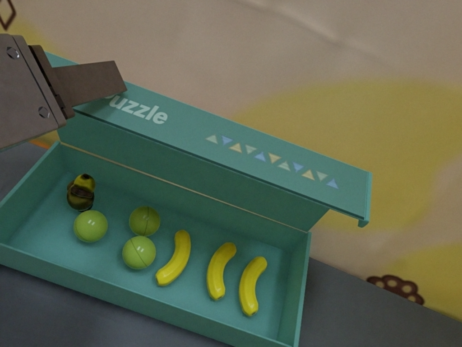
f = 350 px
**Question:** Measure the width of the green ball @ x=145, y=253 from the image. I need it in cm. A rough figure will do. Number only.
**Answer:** 3

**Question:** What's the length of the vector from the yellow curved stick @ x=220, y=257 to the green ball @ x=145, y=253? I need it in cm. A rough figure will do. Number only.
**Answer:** 8

